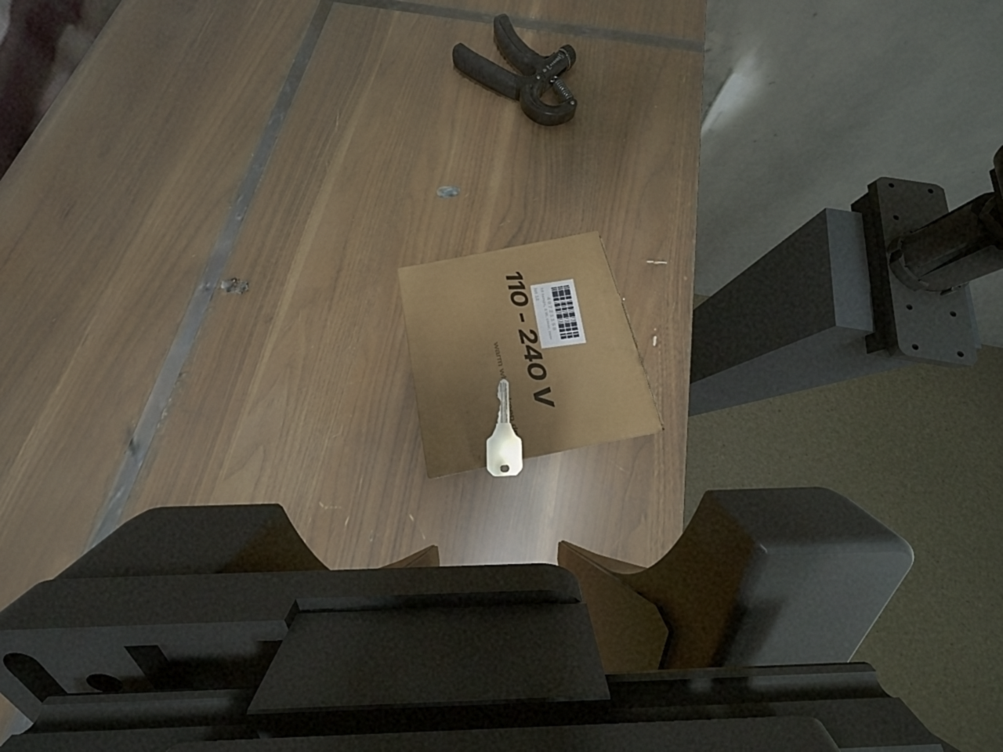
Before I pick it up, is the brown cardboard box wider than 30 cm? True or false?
False
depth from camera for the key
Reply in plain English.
Around 20.8 cm.
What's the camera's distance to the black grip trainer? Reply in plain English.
It's roughly 38.7 cm from the lens.
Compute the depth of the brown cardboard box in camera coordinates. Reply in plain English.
Roughly 23.2 cm from the viewpoint.
